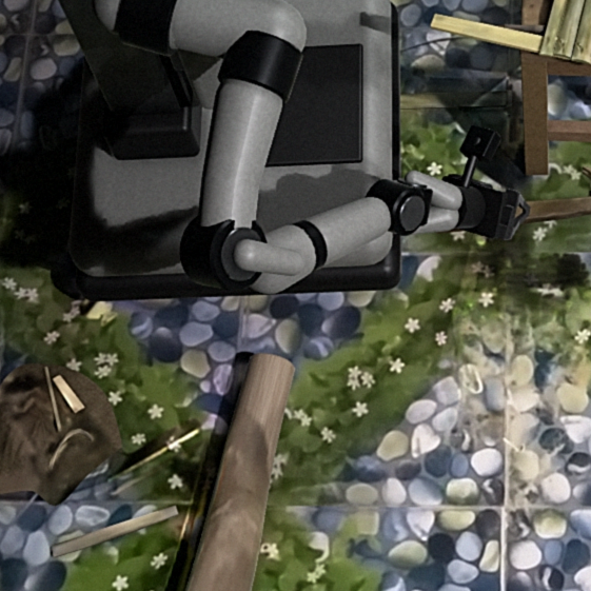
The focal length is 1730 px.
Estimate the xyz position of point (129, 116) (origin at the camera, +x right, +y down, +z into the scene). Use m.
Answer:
(-0.239, -0.258, 2.494)

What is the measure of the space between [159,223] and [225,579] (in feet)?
1.70

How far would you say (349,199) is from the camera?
8.162 ft

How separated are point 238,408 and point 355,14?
0.62 meters

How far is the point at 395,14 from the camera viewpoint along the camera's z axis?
2714 mm

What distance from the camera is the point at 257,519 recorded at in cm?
245.3

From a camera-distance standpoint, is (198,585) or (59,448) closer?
(198,585)

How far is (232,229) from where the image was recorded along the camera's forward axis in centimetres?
200.4

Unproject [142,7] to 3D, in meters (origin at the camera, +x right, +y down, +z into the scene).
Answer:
(-0.178, -0.335, 2.019)

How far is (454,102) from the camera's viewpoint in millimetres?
2733

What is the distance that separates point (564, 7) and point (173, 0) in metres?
0.59

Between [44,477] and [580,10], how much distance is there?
1033 mm

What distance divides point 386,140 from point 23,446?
0.70 metres

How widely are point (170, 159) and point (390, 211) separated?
1.606ft

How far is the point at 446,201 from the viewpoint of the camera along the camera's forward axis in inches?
89.35

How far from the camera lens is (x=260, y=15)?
2.01 m

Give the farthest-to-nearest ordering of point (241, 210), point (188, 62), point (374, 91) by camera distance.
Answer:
point (374, 91) → point (188, 62) → point (241, 210)

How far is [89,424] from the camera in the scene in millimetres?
2597

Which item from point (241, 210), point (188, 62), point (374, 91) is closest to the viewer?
point (241, 210)

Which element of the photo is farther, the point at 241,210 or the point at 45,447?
the point at 45,447

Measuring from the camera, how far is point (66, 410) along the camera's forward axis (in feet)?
8.57

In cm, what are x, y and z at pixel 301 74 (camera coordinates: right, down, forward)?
(0.9, -33.0, 257.3)

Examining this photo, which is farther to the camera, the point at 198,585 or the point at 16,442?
the point at 16,442
